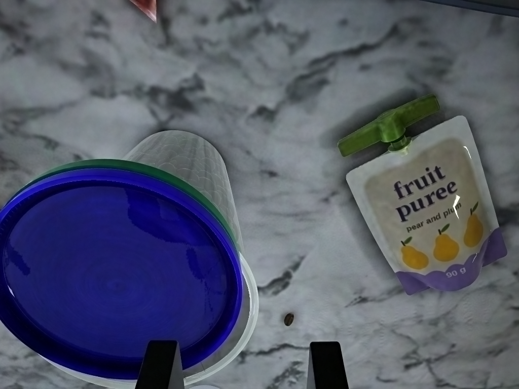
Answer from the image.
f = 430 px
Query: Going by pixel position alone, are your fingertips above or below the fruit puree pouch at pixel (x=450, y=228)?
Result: Below.
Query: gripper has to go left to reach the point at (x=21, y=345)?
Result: Yes.
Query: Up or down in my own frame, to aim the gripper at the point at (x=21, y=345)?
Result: Down.
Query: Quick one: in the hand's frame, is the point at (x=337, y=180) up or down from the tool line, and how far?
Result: Down 0.034 metres.
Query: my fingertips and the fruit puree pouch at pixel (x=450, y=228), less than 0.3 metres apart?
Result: Yes.
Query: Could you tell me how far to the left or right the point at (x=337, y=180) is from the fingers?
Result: Right 0.055 metres.
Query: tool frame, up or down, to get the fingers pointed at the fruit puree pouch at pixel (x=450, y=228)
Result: Down.
